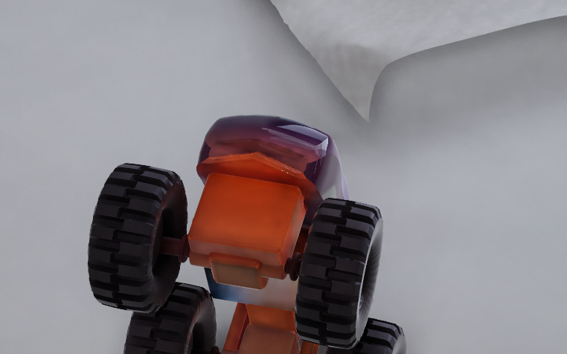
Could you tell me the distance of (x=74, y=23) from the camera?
0.795m

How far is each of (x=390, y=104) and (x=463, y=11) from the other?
1.07 inches

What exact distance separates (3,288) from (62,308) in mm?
15

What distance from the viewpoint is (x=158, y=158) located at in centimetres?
75.5

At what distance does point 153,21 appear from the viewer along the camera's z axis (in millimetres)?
794

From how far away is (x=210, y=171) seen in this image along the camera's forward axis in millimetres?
653

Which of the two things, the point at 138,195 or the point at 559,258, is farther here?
the point at 559,258

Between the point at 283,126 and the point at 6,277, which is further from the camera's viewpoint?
the point at 6,277

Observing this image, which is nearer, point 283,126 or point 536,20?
point 283,126

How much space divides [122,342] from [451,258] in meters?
0.073

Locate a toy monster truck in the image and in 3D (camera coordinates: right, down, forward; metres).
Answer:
(271, 215), at (-0.002, 0.007, 0.645)

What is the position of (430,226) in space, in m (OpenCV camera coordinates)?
(0.031, 0.011, 0.732)

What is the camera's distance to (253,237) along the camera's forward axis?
64.3cm

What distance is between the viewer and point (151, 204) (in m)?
0.642

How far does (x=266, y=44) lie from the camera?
0.785 m

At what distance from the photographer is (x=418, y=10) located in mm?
763

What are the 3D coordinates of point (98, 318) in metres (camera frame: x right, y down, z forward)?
(-0.039, 0.030, 0.715)

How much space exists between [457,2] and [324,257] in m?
0.143
